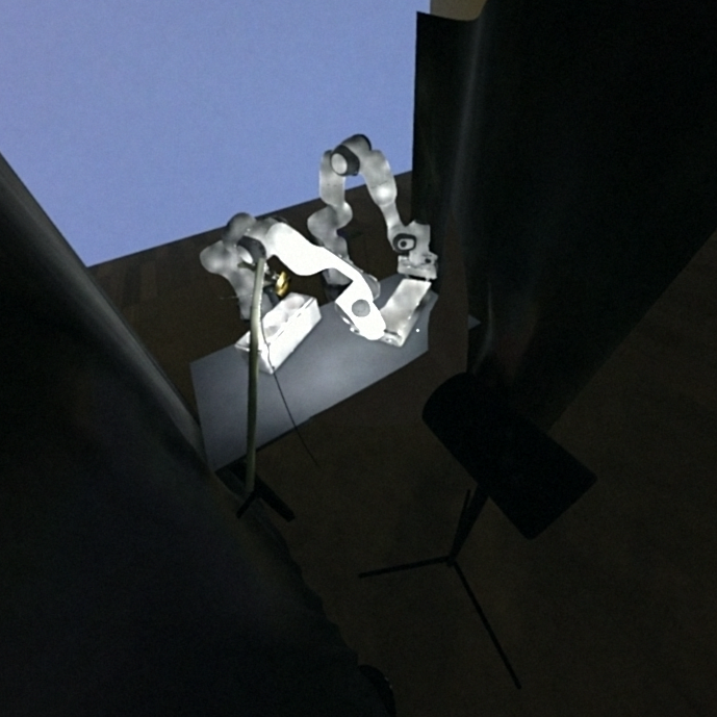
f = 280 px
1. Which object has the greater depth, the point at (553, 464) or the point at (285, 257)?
the point at (285, 257)
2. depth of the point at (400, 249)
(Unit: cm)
about 127 cm
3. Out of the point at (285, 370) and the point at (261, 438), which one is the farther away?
the point at (285, 370)
